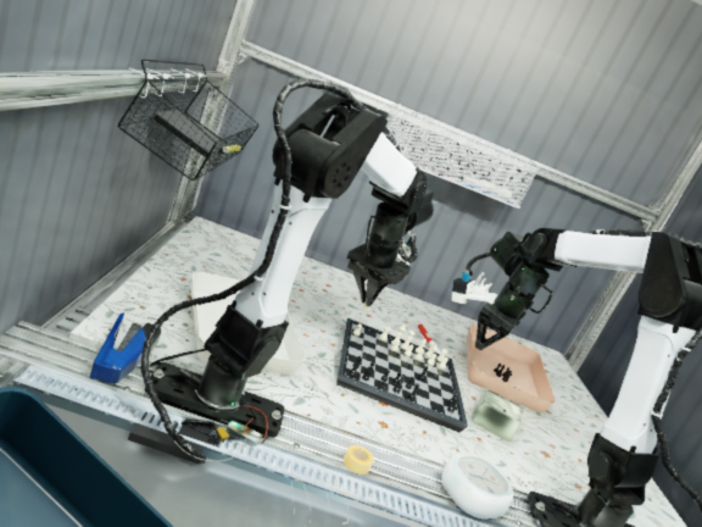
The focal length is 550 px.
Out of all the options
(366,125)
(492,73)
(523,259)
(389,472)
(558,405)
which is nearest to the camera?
(366,125)

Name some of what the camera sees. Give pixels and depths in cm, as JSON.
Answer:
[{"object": "blue stapler", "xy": [115, 367], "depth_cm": 73.8}, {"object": "pale green box", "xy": [506, 425], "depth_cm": 101.7}]

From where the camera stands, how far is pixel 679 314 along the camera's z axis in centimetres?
78.2

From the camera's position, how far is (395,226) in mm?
924

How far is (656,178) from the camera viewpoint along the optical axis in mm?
1466

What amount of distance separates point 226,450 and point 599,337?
4.026ft

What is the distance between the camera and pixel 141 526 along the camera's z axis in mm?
496

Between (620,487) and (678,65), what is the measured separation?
3.446ft

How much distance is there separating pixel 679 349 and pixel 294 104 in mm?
1027

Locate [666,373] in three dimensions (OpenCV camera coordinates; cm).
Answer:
(45.2, 15.9, 80.3)

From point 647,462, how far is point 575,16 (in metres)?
1.030

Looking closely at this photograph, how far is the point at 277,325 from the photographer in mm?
754

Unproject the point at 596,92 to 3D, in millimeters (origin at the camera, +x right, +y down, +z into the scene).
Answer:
(615, -430, 1395)

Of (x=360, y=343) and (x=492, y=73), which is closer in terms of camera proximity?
(x=360, y=343)

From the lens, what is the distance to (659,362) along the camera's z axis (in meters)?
0.800

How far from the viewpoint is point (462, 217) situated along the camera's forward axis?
4.977ft

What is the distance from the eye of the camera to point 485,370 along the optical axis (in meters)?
1.274

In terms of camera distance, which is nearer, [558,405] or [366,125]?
[366,125]
